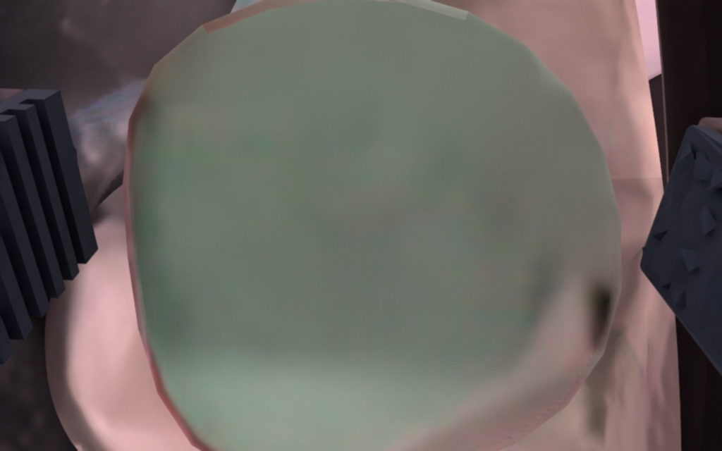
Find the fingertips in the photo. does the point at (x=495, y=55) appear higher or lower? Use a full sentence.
The point at (x=495, y=55) is higher in the photo.
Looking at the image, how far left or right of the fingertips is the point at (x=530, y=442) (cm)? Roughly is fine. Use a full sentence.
The lateral offset of the point at (x=530, y=442) from the gripper fingertips is 4 centimetres right.
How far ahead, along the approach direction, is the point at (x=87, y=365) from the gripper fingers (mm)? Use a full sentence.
Along where the gripper points, the separation between its tips and the point at (x=87, y=365) is 14 millimetres.
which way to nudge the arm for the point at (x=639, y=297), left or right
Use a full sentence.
In the photo, the point at (x=639, y=297) is found to the right of the gripper.
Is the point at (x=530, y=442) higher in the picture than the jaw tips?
No.
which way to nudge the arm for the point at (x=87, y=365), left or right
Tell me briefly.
The point at (x=87, y=365) is positioned to the gripper's left.
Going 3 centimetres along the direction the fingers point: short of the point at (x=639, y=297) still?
No
